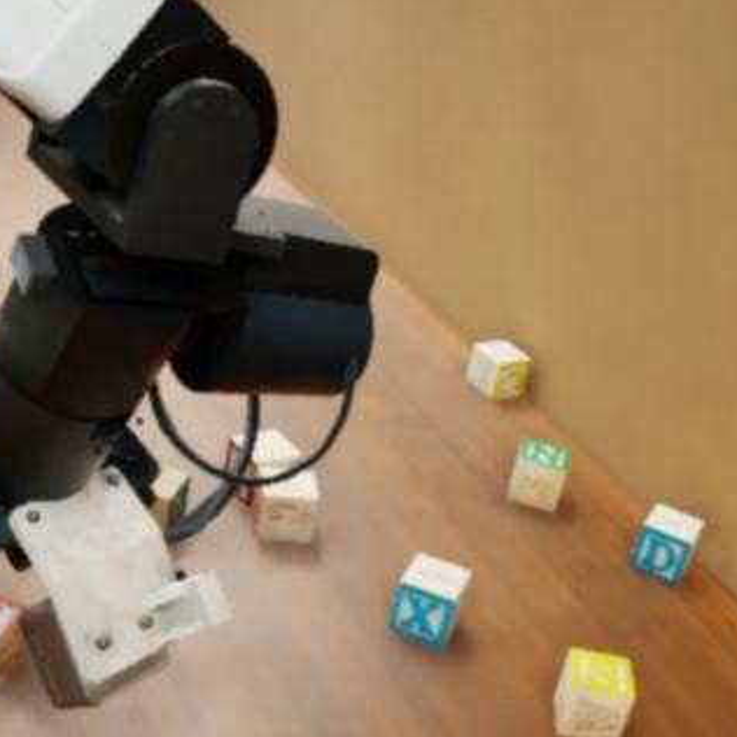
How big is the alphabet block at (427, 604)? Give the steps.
Real size ≈ 4.2 cm
Edges: (416, 638), (442, 560)
Apparent size = √((442 - 416)² + (638 - 560)²) = 82 px
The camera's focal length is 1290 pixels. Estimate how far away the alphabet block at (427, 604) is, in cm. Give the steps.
Distance from the camera = focal length × real size / apparent size = 1290 × 4.2 / 82 = 66.1 cm
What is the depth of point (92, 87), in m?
0.36
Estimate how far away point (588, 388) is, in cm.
85.0
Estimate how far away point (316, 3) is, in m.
1.13
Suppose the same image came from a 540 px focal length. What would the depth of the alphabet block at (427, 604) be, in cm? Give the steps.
Distance from the camera = focal length × real size / apparent size = 540 × 4.2 / 82 = 27.7 cm
